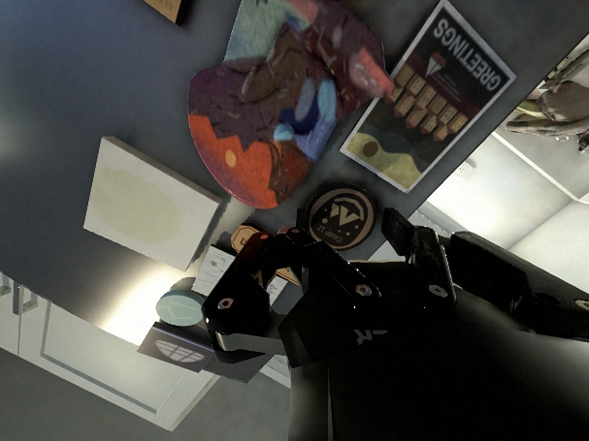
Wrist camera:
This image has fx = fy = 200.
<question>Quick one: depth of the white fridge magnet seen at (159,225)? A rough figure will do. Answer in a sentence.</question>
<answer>The white fridge magnet seen at (159,225) has a depth from the camera of 17 cm.</answer>
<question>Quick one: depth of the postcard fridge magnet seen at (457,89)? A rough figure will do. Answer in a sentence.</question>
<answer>The postcard fridge magnet seen at (457,89) has a depth from the camera of 12 cm.</answer>
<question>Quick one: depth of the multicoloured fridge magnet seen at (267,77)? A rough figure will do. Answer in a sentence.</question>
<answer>The multicoloured fridge magnet seen at (267,77) has a depth from the camera of 12 cm.</answer>
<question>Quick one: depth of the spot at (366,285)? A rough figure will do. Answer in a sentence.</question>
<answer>The spot at (366,285) has a depth from the camera of 7 cm.</answer>
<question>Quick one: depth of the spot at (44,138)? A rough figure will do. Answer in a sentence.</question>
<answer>The spot at (44,138) has a depth from the camera of 17 cm.</answer>
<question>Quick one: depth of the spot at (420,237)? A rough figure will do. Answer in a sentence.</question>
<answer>The spot at (420,237) has a depth from the camera of 11 cm.</answer>
